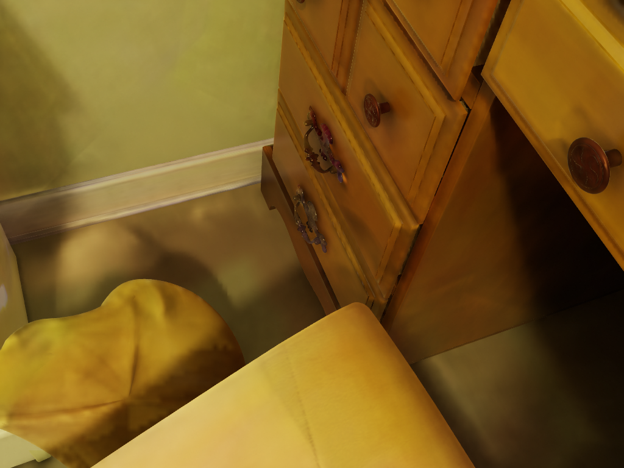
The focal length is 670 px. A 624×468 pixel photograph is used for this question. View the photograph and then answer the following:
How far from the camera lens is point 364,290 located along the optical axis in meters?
0.801

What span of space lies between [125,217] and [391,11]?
27.21 inches

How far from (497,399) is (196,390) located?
1.529 ft

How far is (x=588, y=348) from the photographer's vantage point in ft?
3.531

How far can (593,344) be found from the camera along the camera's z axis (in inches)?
42.55

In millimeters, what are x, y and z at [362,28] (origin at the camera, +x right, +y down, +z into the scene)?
(47, -192, 620)

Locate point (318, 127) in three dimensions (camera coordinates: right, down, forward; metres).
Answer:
(0.008, -0.128, 0.800)

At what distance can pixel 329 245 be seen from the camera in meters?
0.884

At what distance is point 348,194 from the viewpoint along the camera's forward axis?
0.763m

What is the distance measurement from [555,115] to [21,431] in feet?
1.823

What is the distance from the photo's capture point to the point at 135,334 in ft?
2.347

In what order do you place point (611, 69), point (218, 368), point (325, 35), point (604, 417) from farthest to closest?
point (604, 417) → point (218, 368) → point (325, 35) → point (611, 69)

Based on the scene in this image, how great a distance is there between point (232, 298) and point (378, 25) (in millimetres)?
581

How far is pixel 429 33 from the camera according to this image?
49.8cm

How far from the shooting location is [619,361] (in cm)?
106.8

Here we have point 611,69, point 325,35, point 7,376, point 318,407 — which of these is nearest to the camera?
point 611,69

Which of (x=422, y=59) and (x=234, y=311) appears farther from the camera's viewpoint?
(x=234, y=311)

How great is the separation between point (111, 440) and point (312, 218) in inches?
14.79

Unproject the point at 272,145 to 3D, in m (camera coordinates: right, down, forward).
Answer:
(-0.064, -0.144, 1.091)

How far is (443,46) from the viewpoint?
485mm

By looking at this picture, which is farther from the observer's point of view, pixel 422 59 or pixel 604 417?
pixel 604 417

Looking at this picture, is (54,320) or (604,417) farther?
(604,417)

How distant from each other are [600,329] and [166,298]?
0.724m
